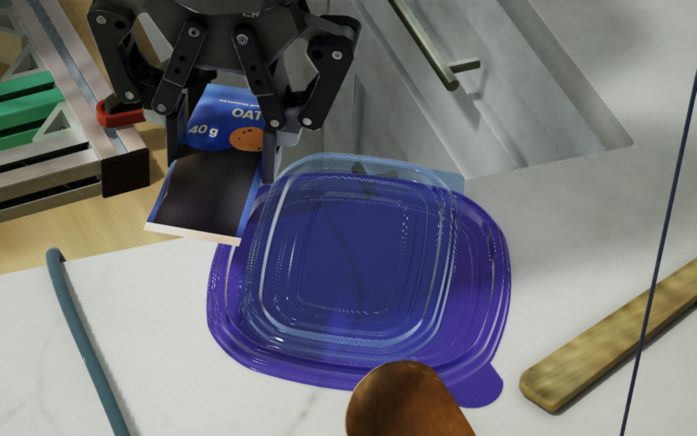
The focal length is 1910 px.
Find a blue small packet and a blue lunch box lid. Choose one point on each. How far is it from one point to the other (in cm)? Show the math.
Blue small packet: pixel (213, 211), depth ≈ 99.1 cm
Blue lunch box lid: pixel (361, 279), depth ≈ 109.4 cm
Gap in the image plane ≈ 8.7 cm
Depth gap = 109.4 - 99.1 = 10.3 cm
Total distance = sqrt(gap in the image plane^2 + depth gap^2) = sqrt(8.7^2 + 10.3^2) = 13.5 cm
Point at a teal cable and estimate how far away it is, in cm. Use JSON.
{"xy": [67, 312], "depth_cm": 103.6}
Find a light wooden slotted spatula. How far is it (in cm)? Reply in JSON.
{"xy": [555, 383], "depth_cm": 104.3}
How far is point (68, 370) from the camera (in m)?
1.048
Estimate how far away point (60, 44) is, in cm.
153.0
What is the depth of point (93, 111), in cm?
147.6
